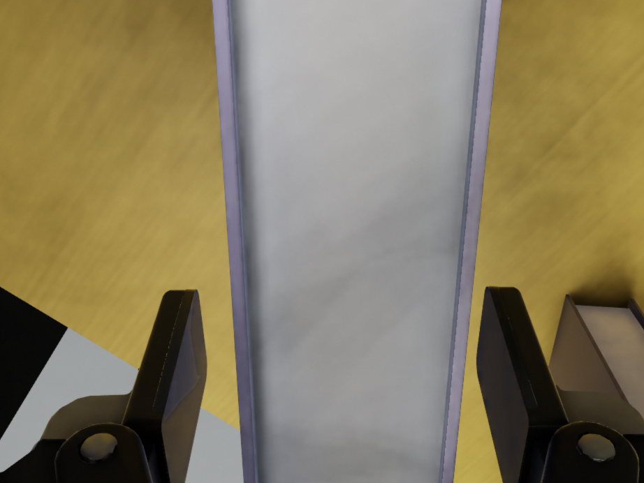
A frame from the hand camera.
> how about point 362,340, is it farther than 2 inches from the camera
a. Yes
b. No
a. Yes
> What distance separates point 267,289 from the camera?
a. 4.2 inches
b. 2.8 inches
a. 4.2 inches
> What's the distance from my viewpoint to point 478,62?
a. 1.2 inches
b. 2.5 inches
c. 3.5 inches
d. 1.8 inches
c. 3.5 inches
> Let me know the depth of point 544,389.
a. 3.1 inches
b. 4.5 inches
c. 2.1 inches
b. 4.5 inches
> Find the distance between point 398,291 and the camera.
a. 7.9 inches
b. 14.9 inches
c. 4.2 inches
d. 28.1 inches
c. 4.2 inches
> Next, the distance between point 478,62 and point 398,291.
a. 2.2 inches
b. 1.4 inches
b. 1.4 inches
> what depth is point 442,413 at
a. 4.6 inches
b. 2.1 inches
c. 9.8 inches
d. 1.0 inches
a. 4.6 inches
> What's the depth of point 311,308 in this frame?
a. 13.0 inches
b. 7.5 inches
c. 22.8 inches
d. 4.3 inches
d. 4.3 inches
